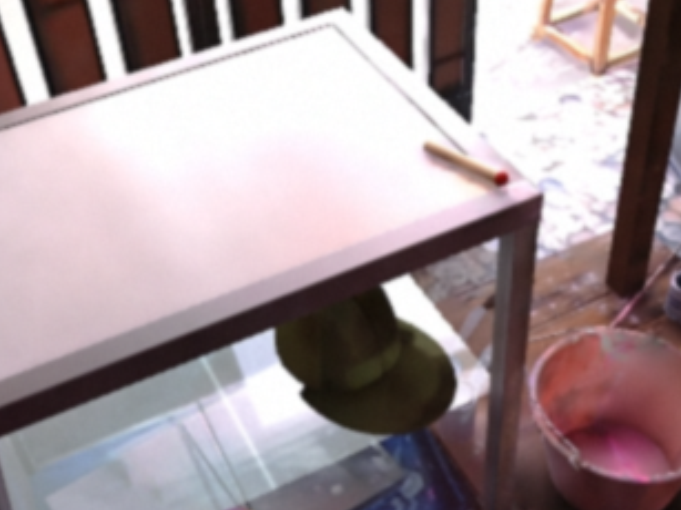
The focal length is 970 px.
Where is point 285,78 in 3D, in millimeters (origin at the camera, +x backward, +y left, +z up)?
(-1052, 61, 192)

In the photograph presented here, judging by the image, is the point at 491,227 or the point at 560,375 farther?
the point at 560,375

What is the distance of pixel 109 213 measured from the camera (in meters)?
0.90

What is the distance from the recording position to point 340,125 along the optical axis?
3.227ft

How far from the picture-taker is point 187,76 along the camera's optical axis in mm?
1068

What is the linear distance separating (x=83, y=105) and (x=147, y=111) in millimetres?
77

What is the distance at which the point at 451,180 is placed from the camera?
909mm

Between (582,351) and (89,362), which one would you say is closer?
(89,362)

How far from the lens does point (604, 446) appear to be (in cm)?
139.1

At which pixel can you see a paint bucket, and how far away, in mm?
(597, 413), 1413 mm

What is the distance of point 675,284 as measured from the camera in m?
1.53

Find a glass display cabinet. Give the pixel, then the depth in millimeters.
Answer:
(98, 324), 802 millimeters

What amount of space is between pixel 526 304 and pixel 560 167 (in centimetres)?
208.1

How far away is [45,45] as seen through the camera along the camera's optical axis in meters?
1.80

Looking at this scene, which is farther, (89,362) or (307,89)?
(307,89)

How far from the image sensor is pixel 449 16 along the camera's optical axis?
226.9 cm

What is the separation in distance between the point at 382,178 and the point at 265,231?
0.417 ft

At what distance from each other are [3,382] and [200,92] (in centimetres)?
41.3

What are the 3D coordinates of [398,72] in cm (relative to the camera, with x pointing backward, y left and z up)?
(-104.4, -6.2, 19.7)
